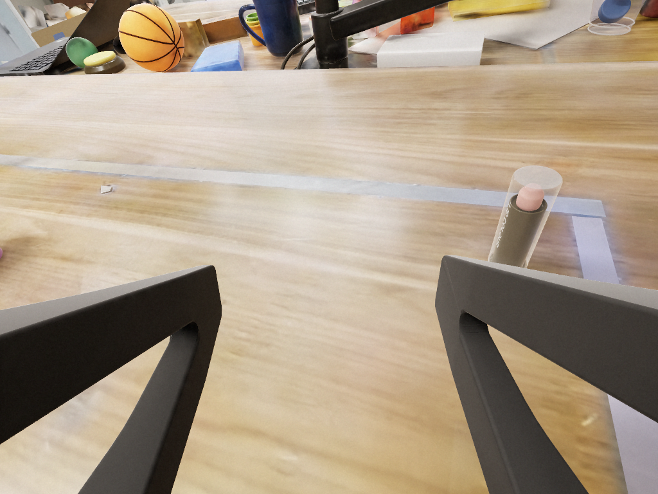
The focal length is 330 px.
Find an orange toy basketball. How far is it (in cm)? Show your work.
Position in the image: (146, 26)
Opposite edges: (124, 50), (178, 23)
Size in the image = √((178 - 124)² + (50 - 23)²) = 60 px
True size ≈ 11.7 cm
Depth = focal length · true size / size in the image = 330 · 11.7 / 60 = 64.3 cm
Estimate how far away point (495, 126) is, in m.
0.318
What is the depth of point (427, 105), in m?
0.364
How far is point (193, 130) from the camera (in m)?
0.406
